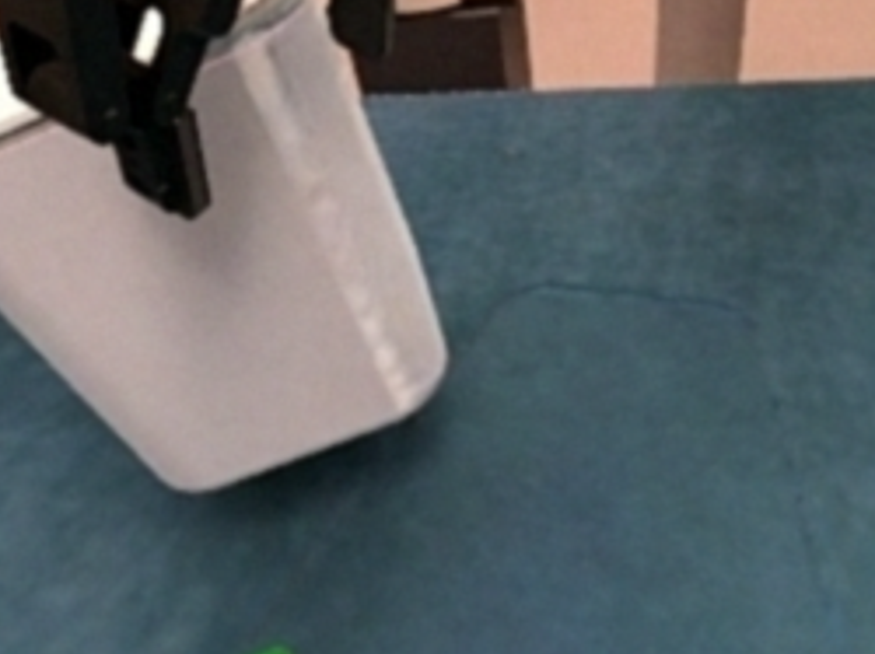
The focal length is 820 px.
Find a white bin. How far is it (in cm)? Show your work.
Location: (281, 379)
Edge pixels: (50, 363), (382, 164)
Span in the image = √((382 − 50)² + (363 − 164)²) = 387 px
Actual span ≈ 13.2 cm
Depth = focal length × actual span / span in the image = 820 × 13.2 / 387 = 28.0 cm
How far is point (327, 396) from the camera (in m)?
0.307
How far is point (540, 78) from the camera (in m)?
1.982
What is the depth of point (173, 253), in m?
0.258
